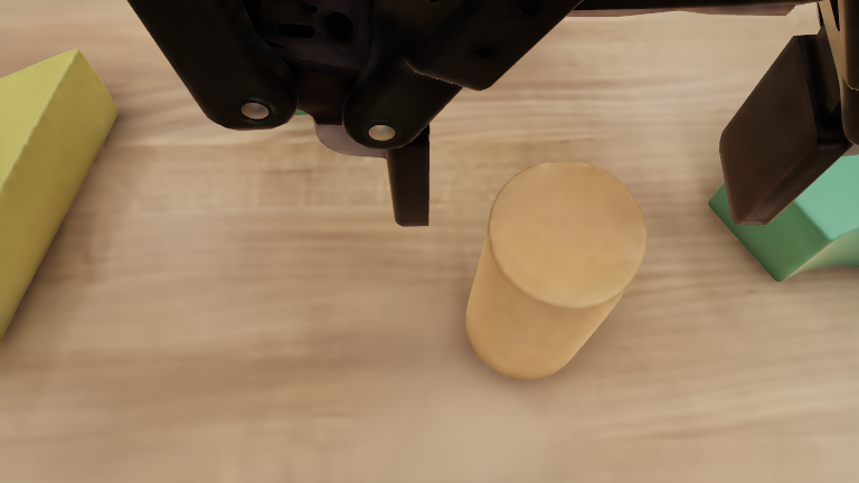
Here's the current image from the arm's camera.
Q1. aim check on the spot at pixel (715, 66), tolerance 0.05m
A1. no

Q2. Seen from my wrist camera, is the spot at pixel (26, 479) above or below my line, and how far?
A2. down 0.052m

Q3. Work out where to send the fingers, relative to themselves, to reach the beige wooden cylinder block at (576, 233).
A3. right 0.003m / down 0.004m / forward 0.012m

